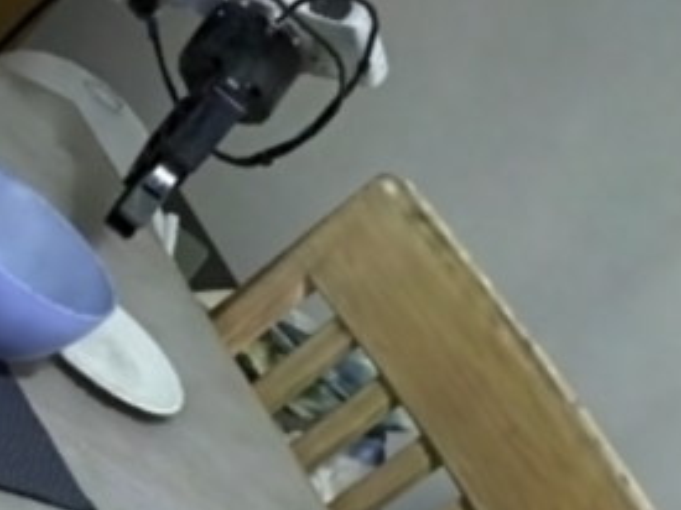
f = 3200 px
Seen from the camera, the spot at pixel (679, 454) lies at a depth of 305 centimeters.
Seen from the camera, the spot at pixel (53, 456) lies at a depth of 192 centimeters.
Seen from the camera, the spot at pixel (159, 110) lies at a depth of 368 centimeters.
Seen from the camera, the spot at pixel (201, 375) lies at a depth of 222 centimeters.
